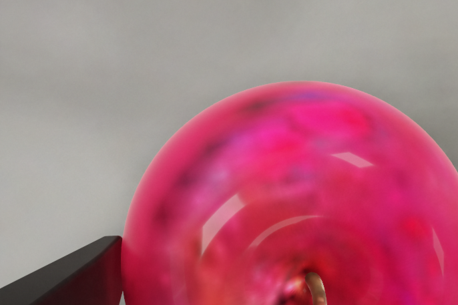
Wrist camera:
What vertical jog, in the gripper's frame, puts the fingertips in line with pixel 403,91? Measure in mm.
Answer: 30 mm up
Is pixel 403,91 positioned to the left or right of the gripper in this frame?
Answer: right
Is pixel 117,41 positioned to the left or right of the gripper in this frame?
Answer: left
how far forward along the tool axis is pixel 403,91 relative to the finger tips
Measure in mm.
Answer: 51 mm
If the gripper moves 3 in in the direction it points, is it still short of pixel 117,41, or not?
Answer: no
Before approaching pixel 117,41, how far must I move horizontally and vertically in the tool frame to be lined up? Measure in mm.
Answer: 56 mm left and 46 mm up
